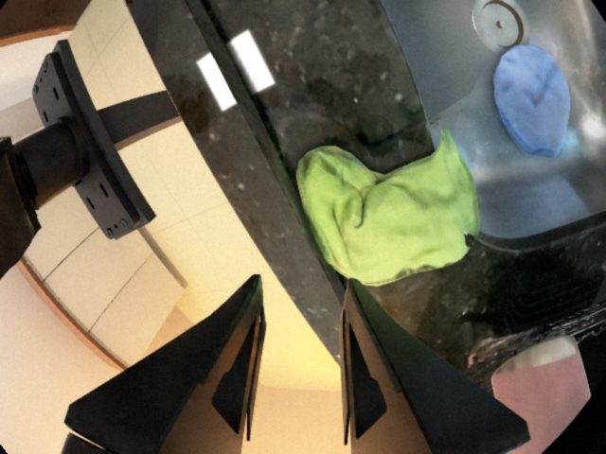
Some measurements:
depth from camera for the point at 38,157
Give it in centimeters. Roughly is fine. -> Approximately 12 centimetres.
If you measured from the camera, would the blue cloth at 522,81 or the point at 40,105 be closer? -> It's the point at 40,105.
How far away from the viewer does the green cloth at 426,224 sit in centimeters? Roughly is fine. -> About 17 centimetres from the camera.
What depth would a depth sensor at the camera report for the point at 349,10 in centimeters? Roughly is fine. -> About 11 centimetres.
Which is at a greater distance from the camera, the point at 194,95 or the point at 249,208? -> The point at 249,208 is farther.
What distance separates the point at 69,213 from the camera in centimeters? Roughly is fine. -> It's roughly 110 centimetres from the lens.
